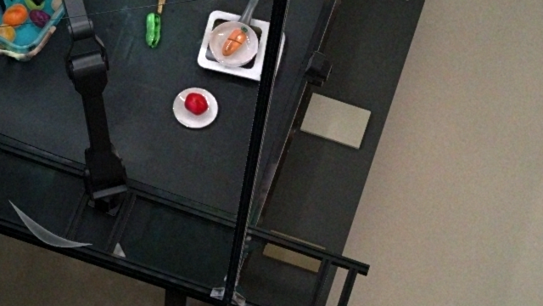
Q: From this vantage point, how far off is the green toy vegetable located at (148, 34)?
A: 3.62 metres
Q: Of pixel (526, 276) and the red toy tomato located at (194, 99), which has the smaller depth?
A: the red toy tomato located at (194, 99)
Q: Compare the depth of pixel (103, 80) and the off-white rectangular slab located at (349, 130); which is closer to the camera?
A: pixel (103, 80)
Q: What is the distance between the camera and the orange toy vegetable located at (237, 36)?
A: 3.58 metres
